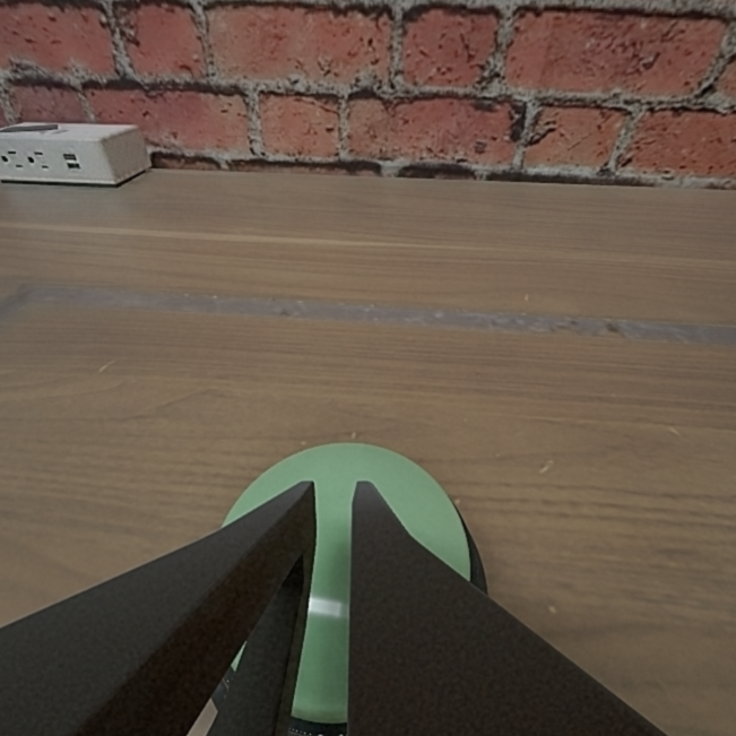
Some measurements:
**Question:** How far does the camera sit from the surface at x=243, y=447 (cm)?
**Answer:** ~17.9 cm

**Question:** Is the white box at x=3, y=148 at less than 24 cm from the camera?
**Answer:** No

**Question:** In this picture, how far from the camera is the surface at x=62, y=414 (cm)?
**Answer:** ~19.5 cm

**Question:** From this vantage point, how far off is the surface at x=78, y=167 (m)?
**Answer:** ~0.419 m

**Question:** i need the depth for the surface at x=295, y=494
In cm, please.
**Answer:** ~7.1 cm

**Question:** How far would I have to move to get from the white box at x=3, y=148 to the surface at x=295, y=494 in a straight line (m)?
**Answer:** ~0.557 m

